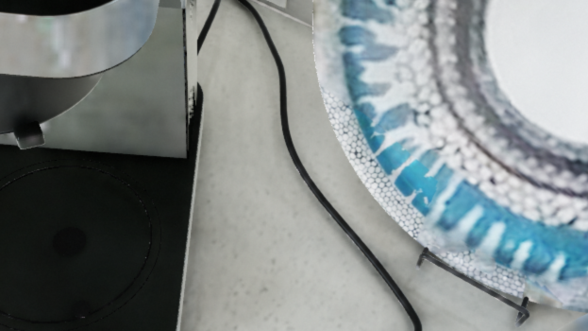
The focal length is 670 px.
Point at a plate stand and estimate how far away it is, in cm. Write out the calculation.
Location: (524, 315)
Edges: (421, 253), (529, 316)
Size in pixels = sqrt((529 - 421)**2 + (316 - 253)**2) = 125 px
Real size ~ 9.0 cm
Depth = focal length * real size / size in pixels = 670 * 9.0 / 125 = 48.2 cm
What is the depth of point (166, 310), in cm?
45.9
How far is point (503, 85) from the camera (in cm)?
49.7
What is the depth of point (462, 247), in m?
0.543
